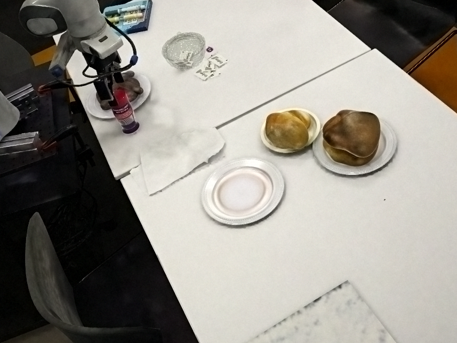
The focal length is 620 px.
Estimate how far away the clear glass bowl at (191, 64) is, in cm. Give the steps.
Actual span: about 10.2 cm
Edge pixels: (171, 66), (204, 54)
Span in the image = sqrt((204 - 171)^2 + (66 - 54)^2) = 35 px
Distance from the camera = focal length * actual span / span in the image = 620 * 10.2 / 35 = 180.7 cm
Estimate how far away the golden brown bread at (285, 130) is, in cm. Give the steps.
Actual span: about 9.8 cm
Edge pixels: (265, 130), (307, 130)
Span in the image = 307 - 265 = 42 px
Distance from the camera = focal length * actual span / span in the image = 620 * 9.8 / 42 = 144.7 cm
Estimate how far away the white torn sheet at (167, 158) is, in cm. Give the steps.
Actual span: about 23.5 cm
Edge pixels: (133, 177), (218, 131)
Span in the image = sqrt((218 - 133)^2 + (177 - 131)^2) = 97 px
Distance from the camera = focal length * actual span / span in the image = 620 * 23.5 / 97 = 150.2 cm
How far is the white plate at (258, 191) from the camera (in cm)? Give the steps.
Actual span: about 19.0 cm
Edge pixels: (202, 204), (283, 177)
Span in the image = sqrt((283 - 202)^2 + (204 - 177)^2) = 85 px
Distance from the camera = focal length * actual span / span in the image = 620 * 19.0 / 85 = 138.6 cm
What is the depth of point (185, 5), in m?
2.047
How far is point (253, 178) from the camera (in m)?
1.427
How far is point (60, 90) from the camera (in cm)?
183.7
